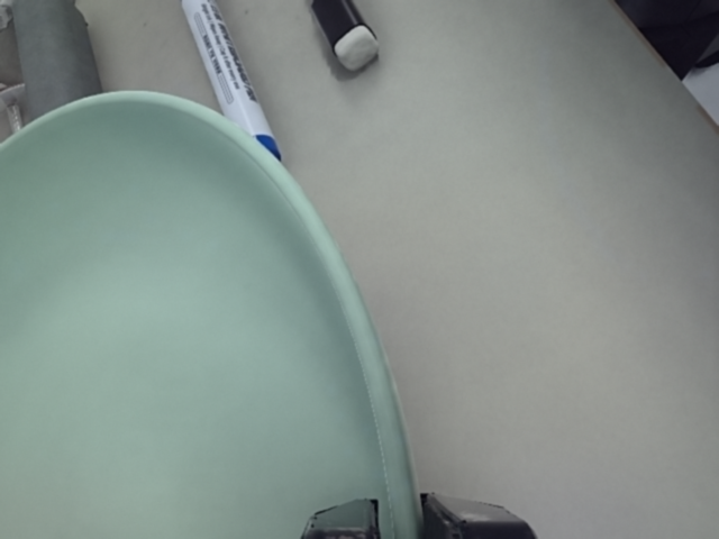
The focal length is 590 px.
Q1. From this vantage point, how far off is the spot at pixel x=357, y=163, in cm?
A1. Depth: 18.9 centimeters.

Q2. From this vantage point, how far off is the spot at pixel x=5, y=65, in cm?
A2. Depth: 30.4 centimeters.

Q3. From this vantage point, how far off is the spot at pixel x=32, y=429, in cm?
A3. Depth: 15.8 centimeters.

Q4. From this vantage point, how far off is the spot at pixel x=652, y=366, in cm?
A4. Depth: 13.0 centimeters.

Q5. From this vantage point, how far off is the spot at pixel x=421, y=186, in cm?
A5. Depth: 17.4 centimeters.

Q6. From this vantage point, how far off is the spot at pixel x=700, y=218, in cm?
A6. Depth: 13.4 centimeters.

